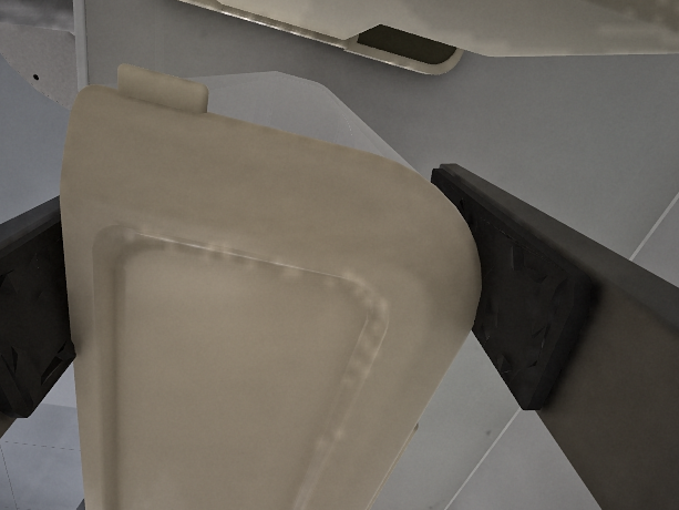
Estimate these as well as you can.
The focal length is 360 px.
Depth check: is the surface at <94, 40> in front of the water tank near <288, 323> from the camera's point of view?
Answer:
no
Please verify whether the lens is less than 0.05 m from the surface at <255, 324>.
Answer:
no
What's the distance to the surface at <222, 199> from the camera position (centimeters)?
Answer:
The distance between the lens and the surface at <222, 199> is 4.9 cm.
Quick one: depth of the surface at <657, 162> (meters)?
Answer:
Along the camera's viewing axis, the surface at <657, 162> is 0.393 m out.
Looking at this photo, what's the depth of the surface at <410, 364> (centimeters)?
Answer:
The surface at <410, 364> has a depth from the camera of 6.5 cm.
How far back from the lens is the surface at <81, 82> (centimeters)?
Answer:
Seen from the camera, the surface at <81, 82> lies at a depth of 29.5 cm.
